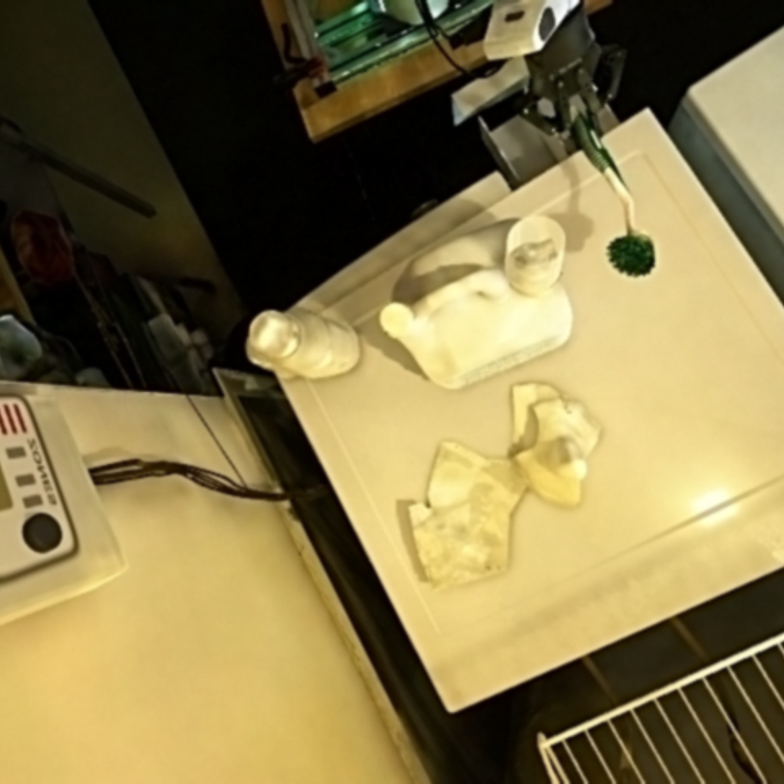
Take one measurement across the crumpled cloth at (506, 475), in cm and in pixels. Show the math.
Actual size ≈ 31.5 cm
Endpoints: (419, 555), (583, 406)
Apparent size = √((583 − 419)² + (555 − 406)²) = 222 px
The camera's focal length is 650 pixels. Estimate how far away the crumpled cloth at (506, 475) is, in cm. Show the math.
Depth = focal length × actual size / apparent size = 650 × 31.5 / 222 = 92.2 cm
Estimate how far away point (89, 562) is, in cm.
56.8
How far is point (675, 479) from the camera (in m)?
0.898
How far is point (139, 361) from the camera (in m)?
1.481
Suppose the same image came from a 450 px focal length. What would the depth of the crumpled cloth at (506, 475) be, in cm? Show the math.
Depth = focal length × actual size / apparent size = 450 × 31.5 / 222 = 63.9 cm
